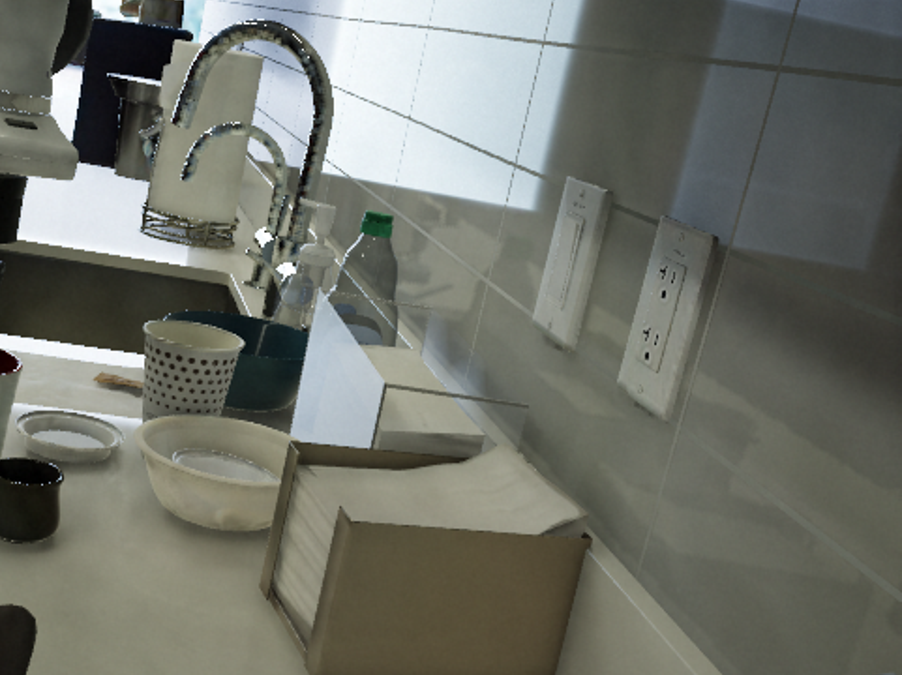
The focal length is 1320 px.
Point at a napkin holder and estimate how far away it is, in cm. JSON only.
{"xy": [396, 589], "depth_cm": 81.3}
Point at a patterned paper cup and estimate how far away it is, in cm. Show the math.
Position in the image: (186, 349)
Opposite edges: (144, 372), (232, 372)
Span in the image = 232 - 144 = 88 px
Physical span: about 7.5 cm
Depth = focal length * physical span / span in the image = 1320 * 7.5 / 88 = 112.5 cm
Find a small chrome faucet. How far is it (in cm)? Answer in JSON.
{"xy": [195, 152], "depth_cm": 190.4}
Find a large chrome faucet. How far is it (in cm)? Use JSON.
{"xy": [180, 120], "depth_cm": 181.9}
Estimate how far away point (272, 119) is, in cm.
256.9
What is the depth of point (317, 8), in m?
2.24
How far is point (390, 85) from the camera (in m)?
1.63
